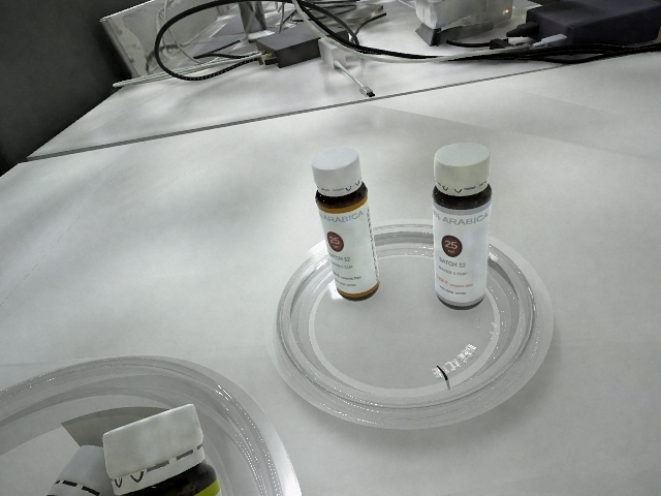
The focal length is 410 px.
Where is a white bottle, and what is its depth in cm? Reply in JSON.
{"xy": [453, 282], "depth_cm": 19.1}
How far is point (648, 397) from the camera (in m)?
0.156
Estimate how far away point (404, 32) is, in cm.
72.7
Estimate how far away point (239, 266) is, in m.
0.267
